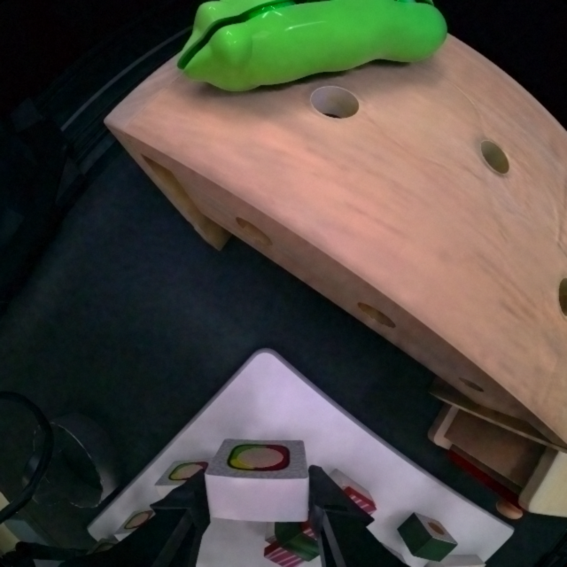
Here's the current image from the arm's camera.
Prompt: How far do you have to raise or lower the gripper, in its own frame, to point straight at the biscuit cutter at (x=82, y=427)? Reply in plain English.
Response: The gripper should go 33 millimetres down.

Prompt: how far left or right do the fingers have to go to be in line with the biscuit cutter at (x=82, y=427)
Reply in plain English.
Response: 143 millimetres left or so.

